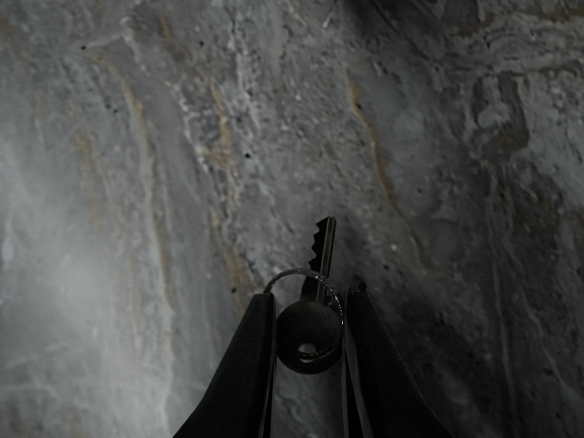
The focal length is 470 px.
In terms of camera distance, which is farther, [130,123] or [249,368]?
[130,123]

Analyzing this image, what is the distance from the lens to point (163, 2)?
0.482 feet

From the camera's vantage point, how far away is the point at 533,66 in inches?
6.00

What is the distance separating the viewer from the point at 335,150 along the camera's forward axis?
146 millimetres

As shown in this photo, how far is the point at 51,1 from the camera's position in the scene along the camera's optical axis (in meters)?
0.145

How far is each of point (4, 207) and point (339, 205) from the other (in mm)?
101

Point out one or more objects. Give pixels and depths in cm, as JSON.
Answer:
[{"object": "key", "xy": [328, 333], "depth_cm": 10.8}]

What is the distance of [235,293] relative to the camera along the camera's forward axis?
14.1 centimetres

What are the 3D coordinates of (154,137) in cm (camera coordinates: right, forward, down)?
(-4.2, 14.3, -2.5)

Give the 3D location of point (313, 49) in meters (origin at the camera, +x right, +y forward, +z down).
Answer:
(0.007, 0.148, -0.054)

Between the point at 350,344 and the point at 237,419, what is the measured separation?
2.6 centimetres

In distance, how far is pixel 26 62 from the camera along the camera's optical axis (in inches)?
5.63

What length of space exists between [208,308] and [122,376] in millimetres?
32

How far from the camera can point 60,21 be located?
0.474 ft

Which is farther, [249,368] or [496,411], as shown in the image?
[496,411]

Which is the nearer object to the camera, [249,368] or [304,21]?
[249,368]

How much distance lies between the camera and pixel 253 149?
14.5cm

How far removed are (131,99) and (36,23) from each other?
0.038 meters
